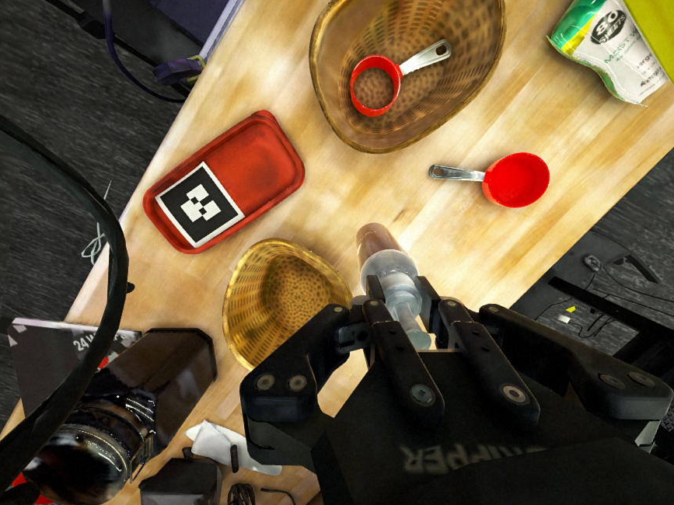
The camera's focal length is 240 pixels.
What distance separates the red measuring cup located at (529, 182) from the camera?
31.7 cm
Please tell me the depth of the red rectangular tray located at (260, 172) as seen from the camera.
35.2 cm
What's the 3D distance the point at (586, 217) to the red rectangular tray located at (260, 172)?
51.2 cm
